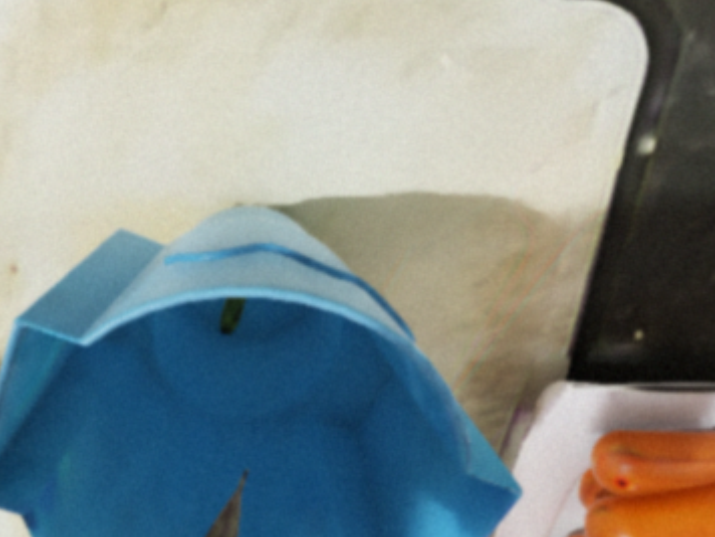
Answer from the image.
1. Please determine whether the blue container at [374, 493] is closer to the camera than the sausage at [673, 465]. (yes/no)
yes
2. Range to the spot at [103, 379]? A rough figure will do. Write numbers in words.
sixteen centimetres
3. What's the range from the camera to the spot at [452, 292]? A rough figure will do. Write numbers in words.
twenty-four centimetres
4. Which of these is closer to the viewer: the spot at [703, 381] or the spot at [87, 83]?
the spot at [87, 83]
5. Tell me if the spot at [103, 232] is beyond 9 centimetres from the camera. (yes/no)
yes
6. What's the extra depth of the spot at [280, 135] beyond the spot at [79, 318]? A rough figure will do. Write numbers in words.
ten centimetres
